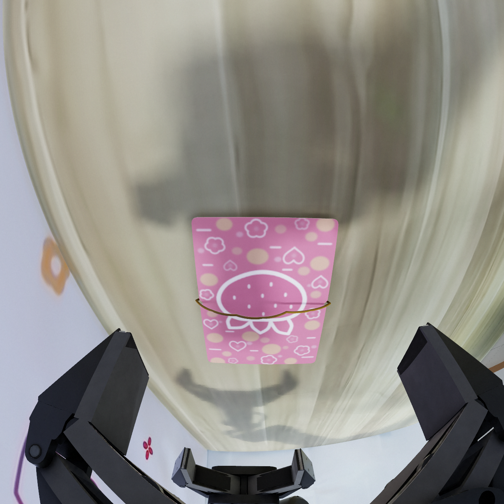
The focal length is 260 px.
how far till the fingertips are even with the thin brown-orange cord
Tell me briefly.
I'd say 0.052 m.
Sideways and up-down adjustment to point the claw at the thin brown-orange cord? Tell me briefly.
Approximately 0.007 m to the left and 0.049 m down.
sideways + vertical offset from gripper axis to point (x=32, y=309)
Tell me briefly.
Go 0.171 m to the left and 0.026 m down.
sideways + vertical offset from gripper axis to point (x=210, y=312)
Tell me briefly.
Shift 0.043 m to the left and 0.058 m down.
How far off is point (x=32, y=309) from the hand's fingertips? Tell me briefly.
0.174 m in a straight line.
